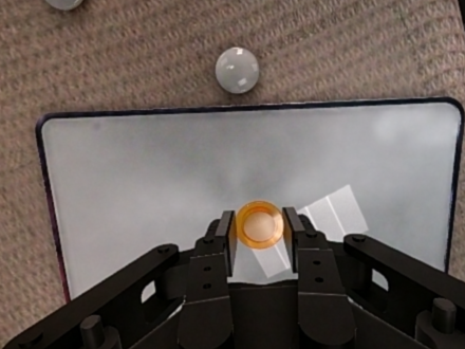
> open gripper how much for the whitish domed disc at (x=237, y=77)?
0.028 m wide.
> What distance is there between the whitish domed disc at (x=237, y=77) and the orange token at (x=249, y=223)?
Estimated: 0.094 m.
